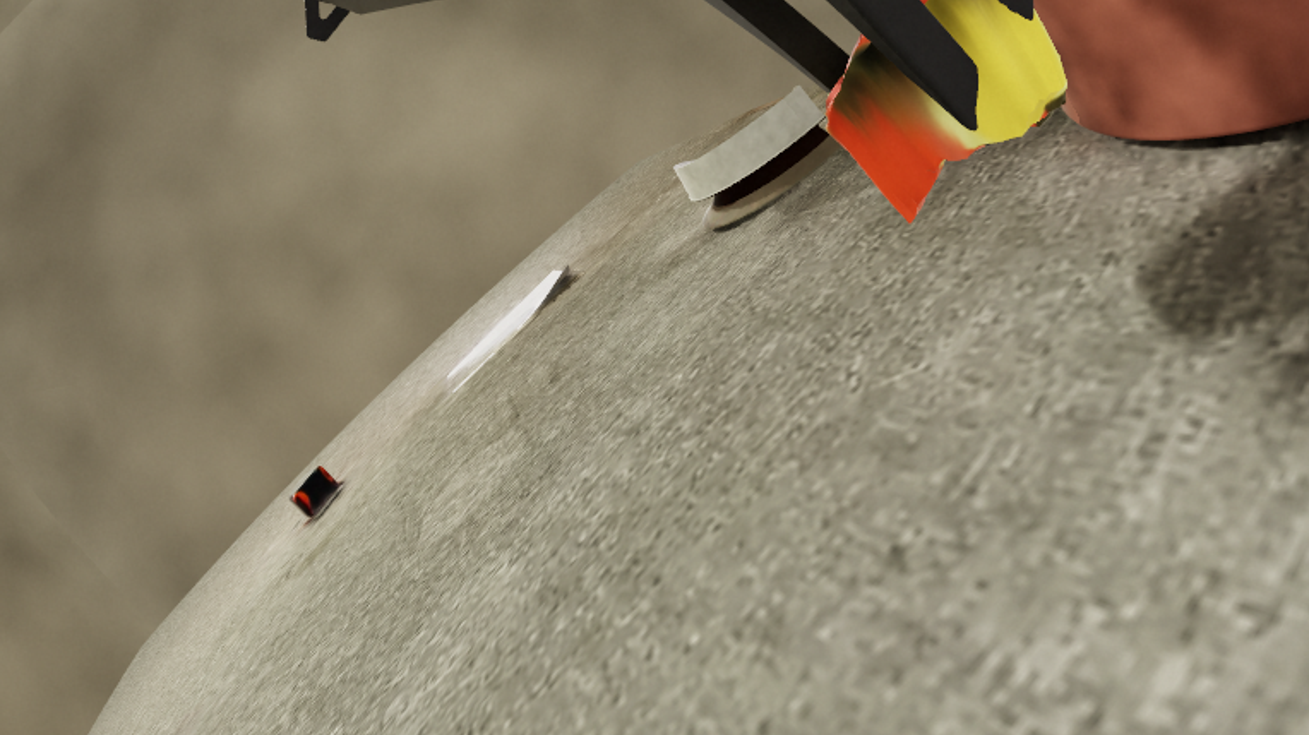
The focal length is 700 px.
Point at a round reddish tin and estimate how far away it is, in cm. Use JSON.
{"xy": [1294, 29], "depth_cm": 14.0}
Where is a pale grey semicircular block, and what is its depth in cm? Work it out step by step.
Location: (785, 146)
Endpoints: (738, 132), (779, 195)
Size in pixels = √((779 - 738)² + (195 - 132)²) = 75 px
True size ≈ 4.7 cm
Distance = focal length × true size / size in pixels = 700 × 4.7 / 75 = 43.9 cm
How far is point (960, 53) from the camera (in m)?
0.121
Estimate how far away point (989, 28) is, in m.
0.119
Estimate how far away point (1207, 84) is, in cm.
17.0
